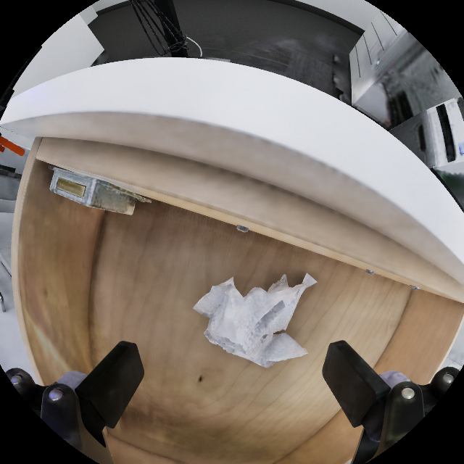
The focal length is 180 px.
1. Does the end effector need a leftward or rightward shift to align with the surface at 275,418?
Right.
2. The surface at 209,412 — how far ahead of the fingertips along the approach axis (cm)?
About 5.7cm.
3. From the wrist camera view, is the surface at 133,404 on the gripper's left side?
Yes.
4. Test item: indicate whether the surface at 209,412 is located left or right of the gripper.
Left.
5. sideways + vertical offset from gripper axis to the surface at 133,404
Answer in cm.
12.8cm to the left; 17.0cm down.
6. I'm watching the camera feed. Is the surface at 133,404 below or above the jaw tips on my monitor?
Below.
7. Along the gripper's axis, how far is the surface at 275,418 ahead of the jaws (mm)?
About 57mm.
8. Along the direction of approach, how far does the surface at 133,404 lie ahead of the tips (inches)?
About 2.2in.
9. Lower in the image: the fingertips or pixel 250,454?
Pixel 250,454.
